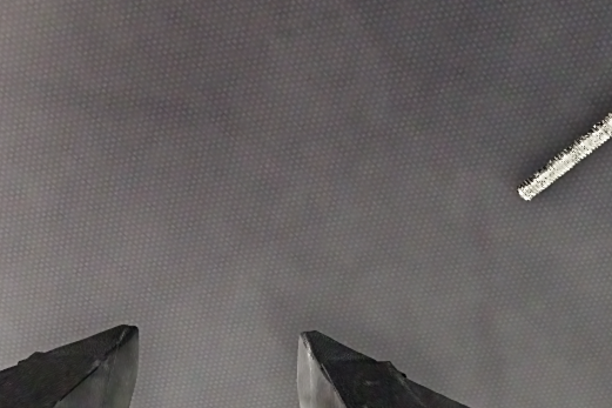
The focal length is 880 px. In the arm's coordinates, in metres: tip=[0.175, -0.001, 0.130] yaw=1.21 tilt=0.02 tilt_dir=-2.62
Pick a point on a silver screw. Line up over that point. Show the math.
Silver screw: pixel (574, 156)
Going straight down, the gripper lands at: (228, 268)
Error right in the picture ≈ 0.070 m
Error up in the picture ≈ 0.032 m
Picture right, in the arm's axes = (cos(yaw), sin(yaw)) = (cos(1.21), sin(1.21)) = (0.353, 0.936)
Picture up, in the arm's axes = (-sin(yaw), cos(yaw)) = (-0.936, 0.353)
Move = error right × picture right + error up × picture up = 0.070 × (0.353, 0.936) + 0.032 × (-0.936, 0.353) = (-0.005, 0.077) m
New position = tip + move = (0.175, -0.001) + (-0.005, 0.077) = (0.170, 0.076) m
Distance to move = √((-0.005)² + 0.077²) = 0.077 m
Lined up before moving (within 0.02 m)? 0.077 ≥ 0.02, so no
